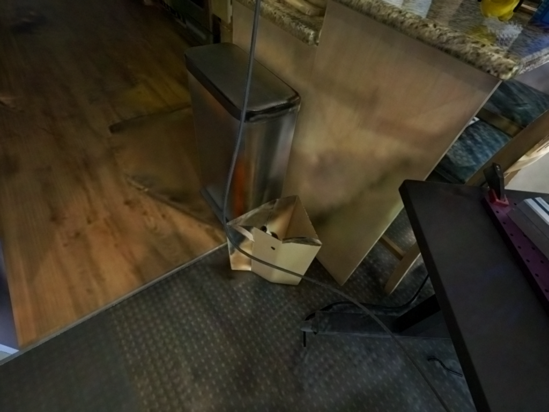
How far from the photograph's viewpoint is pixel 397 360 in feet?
3.387

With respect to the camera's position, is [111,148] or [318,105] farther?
[111,148]

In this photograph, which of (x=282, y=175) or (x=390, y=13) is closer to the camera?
(x=390, y=13)

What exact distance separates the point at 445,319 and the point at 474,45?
0.460 metres

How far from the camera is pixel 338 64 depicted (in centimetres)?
73.8

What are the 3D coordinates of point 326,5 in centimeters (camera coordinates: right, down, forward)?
(15.5, -60.1, 81.2)

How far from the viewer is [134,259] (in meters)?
1.164

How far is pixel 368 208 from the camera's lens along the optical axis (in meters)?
0.868

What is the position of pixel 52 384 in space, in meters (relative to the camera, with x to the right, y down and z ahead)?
(-0.715, 0.575, 0.872)

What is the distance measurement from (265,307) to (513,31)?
42.24 inches

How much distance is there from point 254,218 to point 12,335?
2.992 ft

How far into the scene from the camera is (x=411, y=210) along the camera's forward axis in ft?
1.695

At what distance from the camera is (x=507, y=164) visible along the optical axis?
642 mm

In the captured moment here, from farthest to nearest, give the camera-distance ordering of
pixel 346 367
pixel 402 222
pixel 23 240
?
pixel 402 222 → pixel 23 240 → pixel 346 367

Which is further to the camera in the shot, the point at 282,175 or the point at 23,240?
the point at 23,240

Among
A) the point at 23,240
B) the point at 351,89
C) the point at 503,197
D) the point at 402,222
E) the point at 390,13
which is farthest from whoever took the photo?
the point at 402,222

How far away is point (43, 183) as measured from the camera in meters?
1.362

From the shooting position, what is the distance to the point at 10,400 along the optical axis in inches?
32.92

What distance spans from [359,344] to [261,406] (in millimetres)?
425

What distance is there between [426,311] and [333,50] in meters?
0.829

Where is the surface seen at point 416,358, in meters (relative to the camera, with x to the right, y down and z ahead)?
(0.551, 0.588, 1.046)

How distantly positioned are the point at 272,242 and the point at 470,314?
0.613 metres

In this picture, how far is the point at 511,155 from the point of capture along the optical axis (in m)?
0.628
